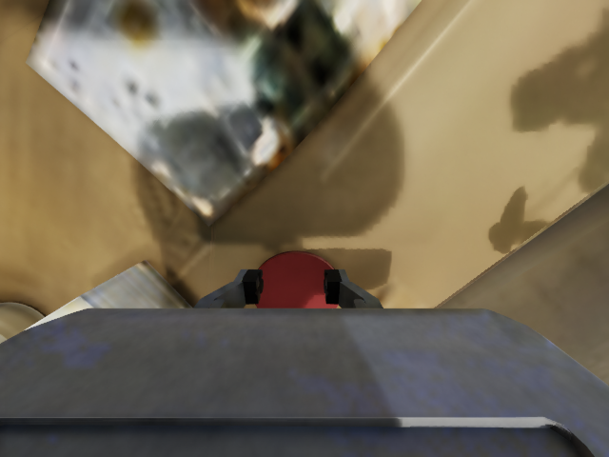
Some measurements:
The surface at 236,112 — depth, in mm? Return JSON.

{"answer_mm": 126}

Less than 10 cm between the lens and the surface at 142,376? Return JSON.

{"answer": true}

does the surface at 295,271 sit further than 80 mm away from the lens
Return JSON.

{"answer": true}

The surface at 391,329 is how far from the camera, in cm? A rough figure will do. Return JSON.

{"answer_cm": 7}

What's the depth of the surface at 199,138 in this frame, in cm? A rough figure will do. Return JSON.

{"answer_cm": 13}

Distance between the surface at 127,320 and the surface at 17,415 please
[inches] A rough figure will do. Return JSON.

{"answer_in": 1}

